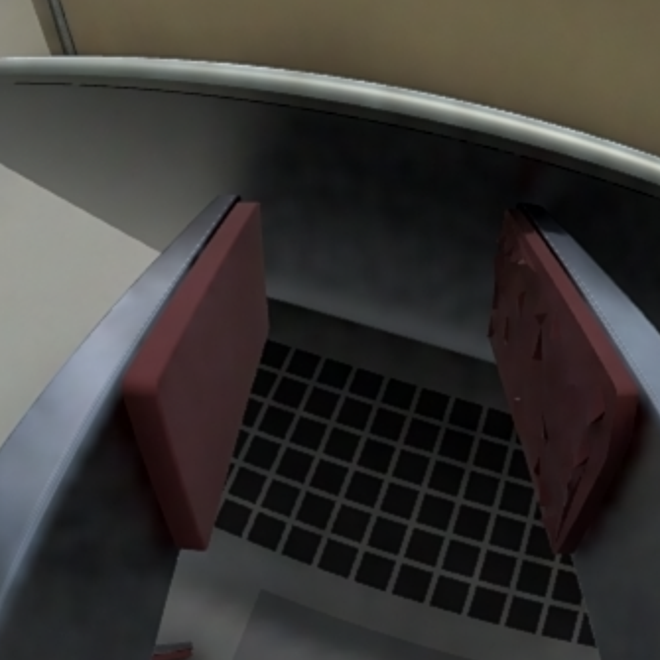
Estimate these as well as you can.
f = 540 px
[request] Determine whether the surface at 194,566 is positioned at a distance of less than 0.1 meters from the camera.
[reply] No
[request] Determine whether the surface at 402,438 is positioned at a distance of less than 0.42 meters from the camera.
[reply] Yes
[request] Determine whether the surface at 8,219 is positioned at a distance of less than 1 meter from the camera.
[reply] Yes
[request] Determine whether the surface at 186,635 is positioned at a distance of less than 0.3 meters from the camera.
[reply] Yes
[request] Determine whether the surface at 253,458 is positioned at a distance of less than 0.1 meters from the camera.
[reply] No
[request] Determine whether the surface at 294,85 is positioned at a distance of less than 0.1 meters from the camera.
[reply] Yes
